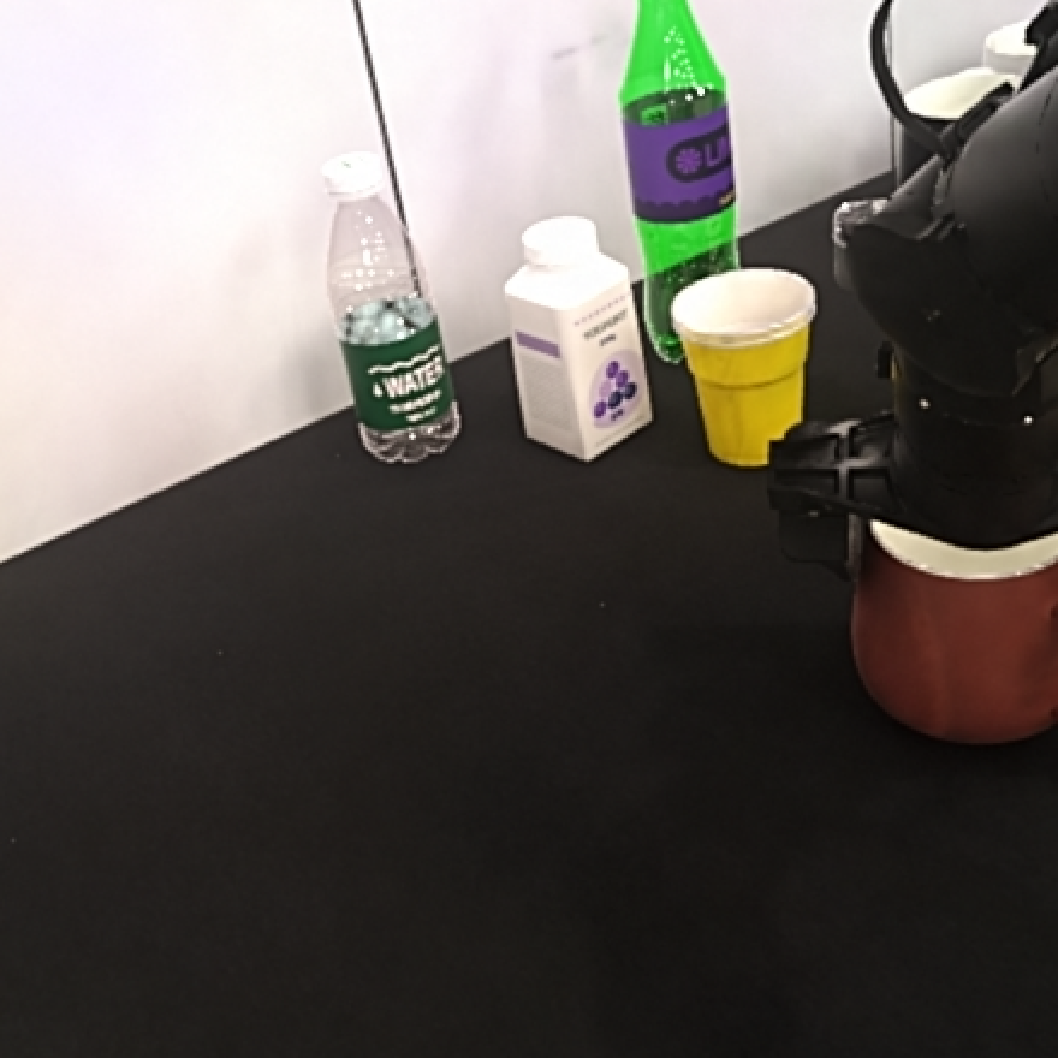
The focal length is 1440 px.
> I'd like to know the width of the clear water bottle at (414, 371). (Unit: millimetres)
About 58 millimeters, judging by the image.
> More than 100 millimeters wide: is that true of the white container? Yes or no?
No
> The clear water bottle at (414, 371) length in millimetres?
I make the clear water bottle at (414, 371) about 179 millimeters.
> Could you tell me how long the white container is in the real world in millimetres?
Approximately 135 millimeters.
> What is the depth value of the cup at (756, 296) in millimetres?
The depth is 788 millimeters.
